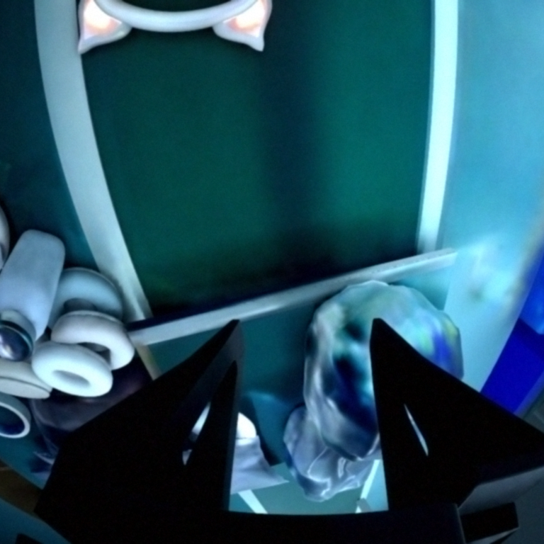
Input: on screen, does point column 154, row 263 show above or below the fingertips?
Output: Above
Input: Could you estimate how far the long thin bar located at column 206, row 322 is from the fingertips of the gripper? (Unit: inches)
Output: ~8.5 in
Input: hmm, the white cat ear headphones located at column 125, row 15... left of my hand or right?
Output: Left
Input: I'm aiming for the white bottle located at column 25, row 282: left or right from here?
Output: Left
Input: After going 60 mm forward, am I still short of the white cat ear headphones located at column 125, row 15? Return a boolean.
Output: True
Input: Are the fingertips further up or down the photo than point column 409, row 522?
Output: Up
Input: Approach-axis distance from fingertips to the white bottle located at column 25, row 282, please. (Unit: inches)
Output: ~2.6 in
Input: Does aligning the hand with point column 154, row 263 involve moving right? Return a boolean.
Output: False
